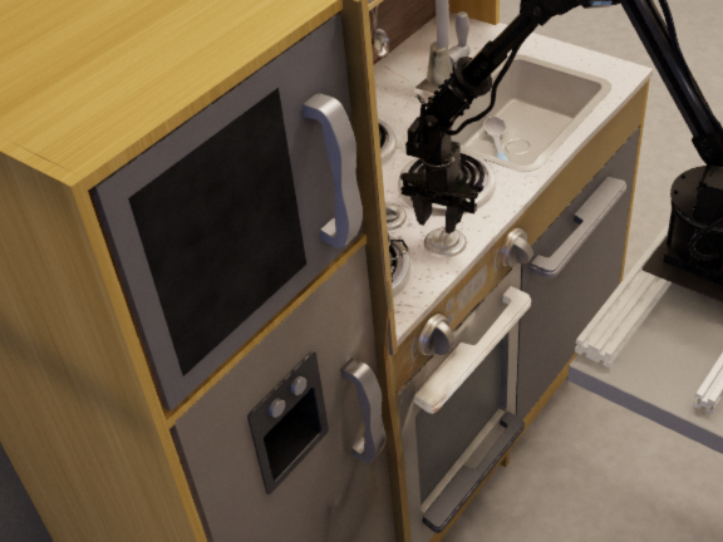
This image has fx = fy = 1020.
1. In the actual world, the oven door at column 470, row 417 is how far from the tap spout at column 443, row 40?
56.5 cm
2. In the actual world, the surface at column 166, row 99 is how far from the panel knob at column 443, row 333?
56.4 cm
3. In the actual world, the surface at column 546, row 527 is how far from the gray fridge door at column 301, row 382?
78.6 cm
4. In the actual world, the surface at column 270, row 345 is how far from the freezer door at column 254, row 152?
22.2 cm
5. In the actual world, the surface at column 313, row 128 is how far from the surface at column 35, row 68?
24.1 cm
6. In the actual world, the surface at column 215, row 281 is how far from the surface at column 621, row 39?
213.8 cm
7. Which one's further back, the surface at column 215, row 281 or the oven door at column 470, row 417?
the oven door at column 470, row 417
8. between the tap spout at column 443, row 40 and the panel knob at column 443, row 333 which is further from camera
the tap spout
